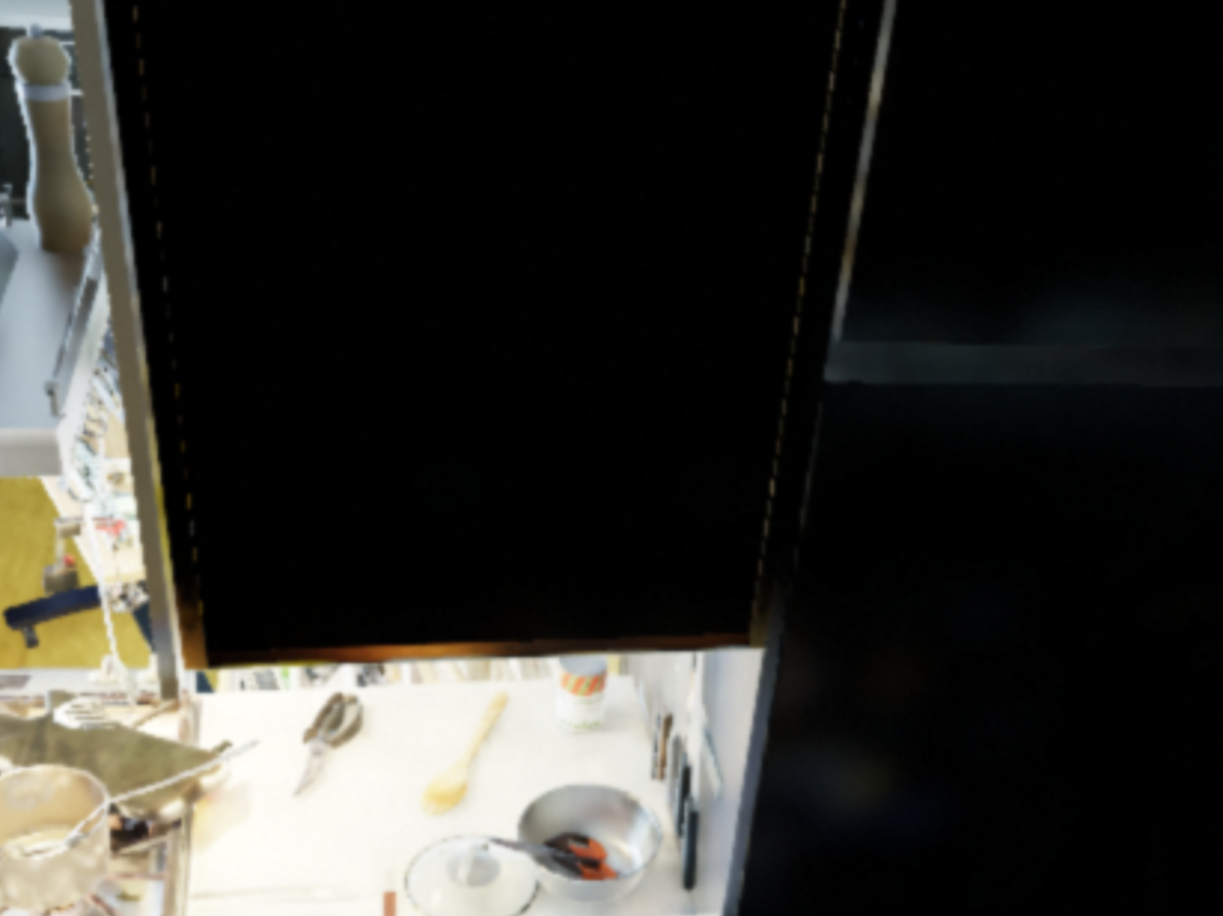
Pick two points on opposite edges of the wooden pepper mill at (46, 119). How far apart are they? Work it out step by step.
True size ≈ 22.7 cm
Endpoints: (31, 24), (68, 252)
Size in pixels = √((68 − 31)² + (252 − 24)²) = 231 px
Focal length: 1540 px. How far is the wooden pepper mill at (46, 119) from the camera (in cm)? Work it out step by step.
Depth = focal length × true size ÷ size in pixels = 1540 × 22.7 ÷ 231 = 151.3 cm
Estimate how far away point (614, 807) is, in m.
2.177
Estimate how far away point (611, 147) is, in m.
1.328
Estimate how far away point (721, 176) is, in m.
1.366
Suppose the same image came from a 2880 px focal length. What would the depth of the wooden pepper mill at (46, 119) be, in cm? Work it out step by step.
Depth = focal length × true size ÷ size in pixels = 2880 × 22.7 ÷ 231 = 283.0 cm
